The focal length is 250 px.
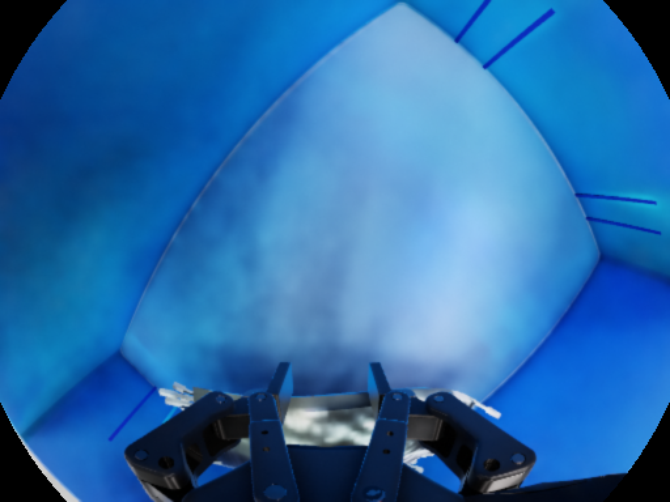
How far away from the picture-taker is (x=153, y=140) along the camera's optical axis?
0.265ft

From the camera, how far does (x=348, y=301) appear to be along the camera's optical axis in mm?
173

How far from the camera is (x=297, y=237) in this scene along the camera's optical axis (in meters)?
0.17

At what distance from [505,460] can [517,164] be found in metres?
0.19

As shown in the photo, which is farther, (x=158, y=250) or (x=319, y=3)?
(x=158, y=250)

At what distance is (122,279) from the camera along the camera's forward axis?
12.9 centimetres

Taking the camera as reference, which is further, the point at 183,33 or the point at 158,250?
the point at 158,250

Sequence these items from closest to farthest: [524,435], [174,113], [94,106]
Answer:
1. [94,106]
2. [174,113]
3. [524,435]

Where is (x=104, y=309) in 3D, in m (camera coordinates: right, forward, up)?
(-0.162, 0.122, -0.041)

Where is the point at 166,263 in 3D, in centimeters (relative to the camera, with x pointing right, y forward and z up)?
(-13.3, 17.0, -1.0)

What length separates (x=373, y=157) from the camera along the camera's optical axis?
0.15 m

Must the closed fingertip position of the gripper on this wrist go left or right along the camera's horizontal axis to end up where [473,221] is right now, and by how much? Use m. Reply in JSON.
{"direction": "right", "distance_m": 0.101}

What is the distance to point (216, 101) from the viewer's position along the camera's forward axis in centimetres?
9.8

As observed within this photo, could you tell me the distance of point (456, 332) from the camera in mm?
177

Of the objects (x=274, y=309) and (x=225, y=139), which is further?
(x=274, y=309)

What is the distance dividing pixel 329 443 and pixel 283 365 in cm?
5.7

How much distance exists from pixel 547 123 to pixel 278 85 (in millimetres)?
199

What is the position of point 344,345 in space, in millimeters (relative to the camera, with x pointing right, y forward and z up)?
(7, 180, -71)

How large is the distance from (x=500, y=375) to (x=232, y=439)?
0.23 metres

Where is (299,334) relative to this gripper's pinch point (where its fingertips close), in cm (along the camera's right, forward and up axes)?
(-2.4, 3.4, 1.6)

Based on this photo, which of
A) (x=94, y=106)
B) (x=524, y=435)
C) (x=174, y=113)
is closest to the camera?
(x=94, y=106)

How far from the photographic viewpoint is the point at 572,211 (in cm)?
15.6

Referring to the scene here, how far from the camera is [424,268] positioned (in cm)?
16.8

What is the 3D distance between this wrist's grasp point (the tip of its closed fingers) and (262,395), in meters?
0.06

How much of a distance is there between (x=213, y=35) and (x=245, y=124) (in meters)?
0.08

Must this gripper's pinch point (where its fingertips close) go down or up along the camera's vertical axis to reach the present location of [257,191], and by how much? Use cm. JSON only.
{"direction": "up", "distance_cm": 11.7}

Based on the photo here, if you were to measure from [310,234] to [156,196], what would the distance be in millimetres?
99
